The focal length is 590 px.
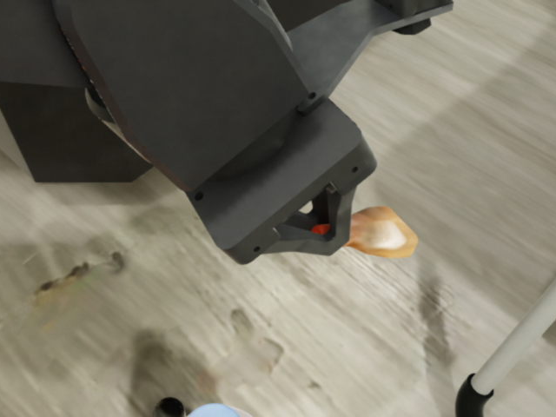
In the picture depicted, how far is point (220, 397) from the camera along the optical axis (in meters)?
0.488

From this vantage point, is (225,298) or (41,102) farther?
(225,298)

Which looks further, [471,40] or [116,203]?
[471,40]

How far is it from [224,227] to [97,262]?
37.7 centimetres

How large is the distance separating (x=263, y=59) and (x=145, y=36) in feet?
0.124

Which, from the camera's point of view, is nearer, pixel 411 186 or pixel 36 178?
pixel 36 178

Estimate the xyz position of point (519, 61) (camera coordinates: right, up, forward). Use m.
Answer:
(0.306, 0.187, 0.746)

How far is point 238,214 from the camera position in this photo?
212 millimetres

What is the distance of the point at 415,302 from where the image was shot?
0.546 metres

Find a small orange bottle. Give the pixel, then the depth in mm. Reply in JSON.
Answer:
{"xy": [372, 231], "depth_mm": 314}

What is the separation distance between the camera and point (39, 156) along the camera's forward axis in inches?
20.48

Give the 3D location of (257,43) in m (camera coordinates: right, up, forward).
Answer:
(-0.006, 0.049, 0.176)

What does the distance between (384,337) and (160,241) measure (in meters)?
0.229

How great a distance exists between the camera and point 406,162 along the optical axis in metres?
0.641

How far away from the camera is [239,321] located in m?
0.527

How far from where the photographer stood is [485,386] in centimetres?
43.1

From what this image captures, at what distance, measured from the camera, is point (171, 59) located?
0.545 ft
